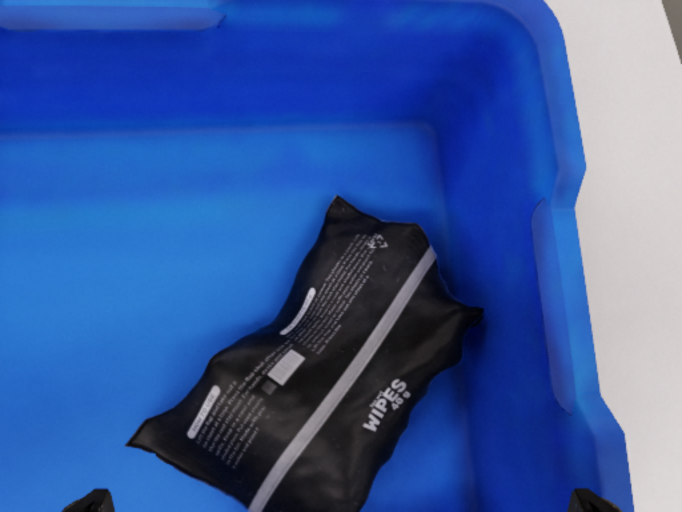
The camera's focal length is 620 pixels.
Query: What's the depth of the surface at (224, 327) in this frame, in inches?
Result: 10.3 inches
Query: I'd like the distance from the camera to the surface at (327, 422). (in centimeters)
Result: 23.5 centimeters
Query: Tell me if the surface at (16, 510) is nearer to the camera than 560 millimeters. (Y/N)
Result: Y
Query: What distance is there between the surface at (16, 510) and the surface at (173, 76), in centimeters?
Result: 17.9 centimeters
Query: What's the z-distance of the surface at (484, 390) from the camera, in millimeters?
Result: 259 millimeters
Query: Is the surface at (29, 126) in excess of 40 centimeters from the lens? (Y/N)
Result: N
